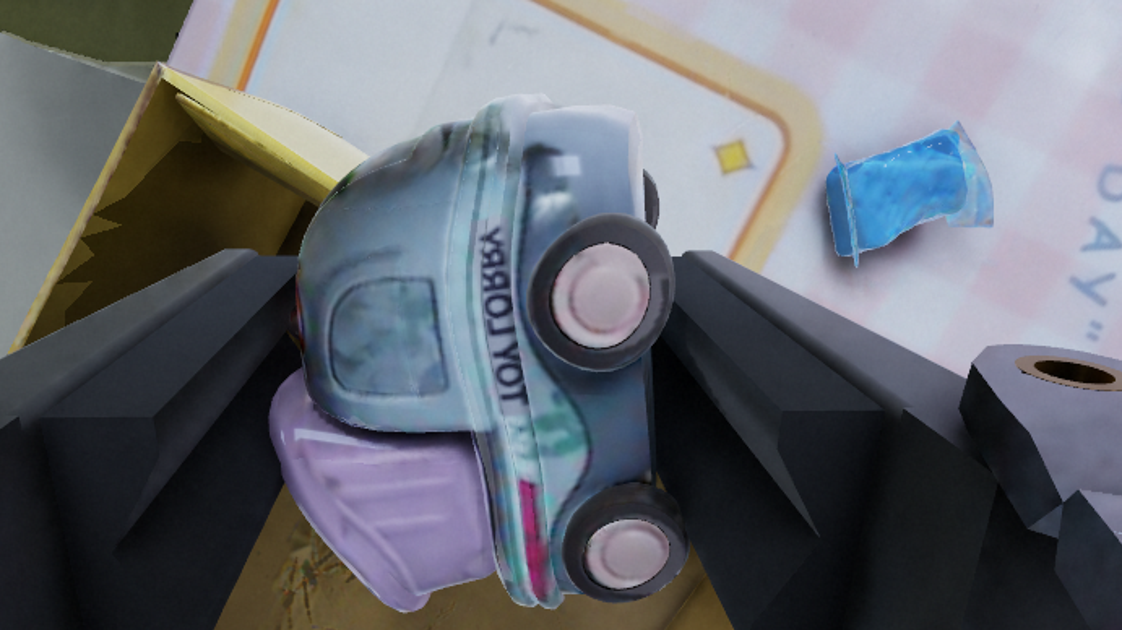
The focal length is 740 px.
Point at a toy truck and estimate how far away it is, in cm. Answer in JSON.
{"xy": [424, 343], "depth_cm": 7.6}
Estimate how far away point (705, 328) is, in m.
0.071
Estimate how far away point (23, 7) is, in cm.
62.8
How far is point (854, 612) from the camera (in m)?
0.057
